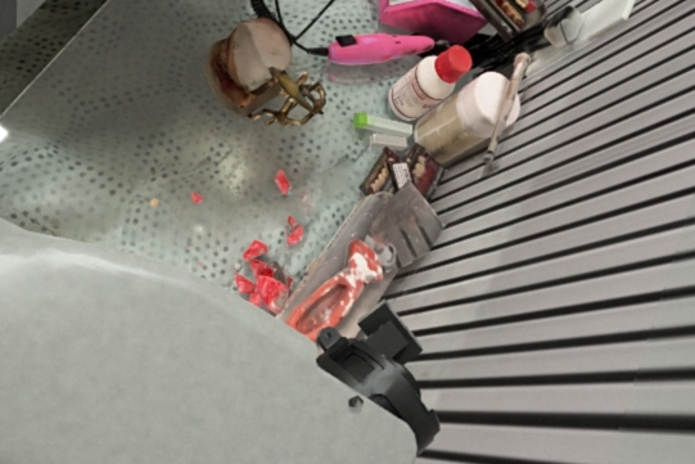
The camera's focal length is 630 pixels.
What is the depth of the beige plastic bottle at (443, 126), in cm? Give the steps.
Real size ≈ 5.5 cm
Edge pixels: (434, 109), (459, 154)
Size in the image = sqrt((459 - 434)^2 + (154 - 109)^2) = 51 px
Depth = focal length * real size / size in the image = 630 * 5.5 / 51 = 67.9 cm
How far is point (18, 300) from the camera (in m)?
0.22
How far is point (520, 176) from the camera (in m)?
0.56
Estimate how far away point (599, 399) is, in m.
0.33
